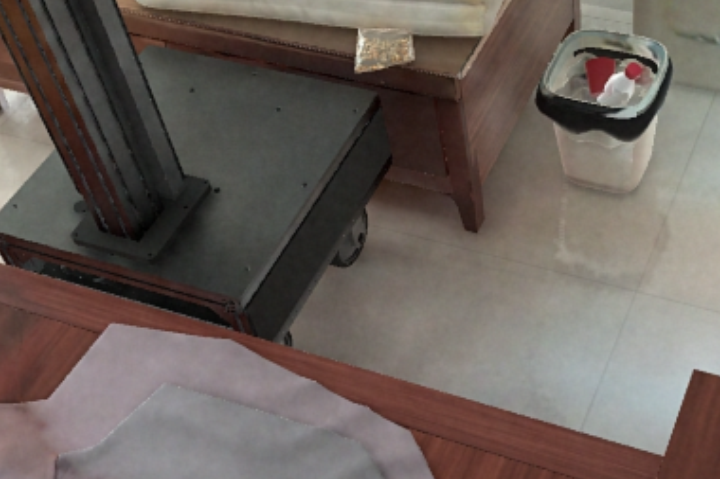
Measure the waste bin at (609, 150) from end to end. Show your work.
Physical size ~ 33.6 cm
Edge pixels: (577, 183), (618, 32)
Size in the image = sqrt((618 - 577)**2 + (183 - 32)**2) = 156 px
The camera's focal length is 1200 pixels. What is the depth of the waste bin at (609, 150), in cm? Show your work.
Depth = focal length * physical size / size in the image = 1200 * 33.6 / 156 = 258.5 cm
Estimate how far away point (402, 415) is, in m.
1.823
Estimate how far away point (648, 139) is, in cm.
251.9
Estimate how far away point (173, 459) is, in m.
1.765
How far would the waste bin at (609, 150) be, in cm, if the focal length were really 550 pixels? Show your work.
Depth = focal length * physical size / size in the image = 550 * 33.6 / 156 = 118.5 cm
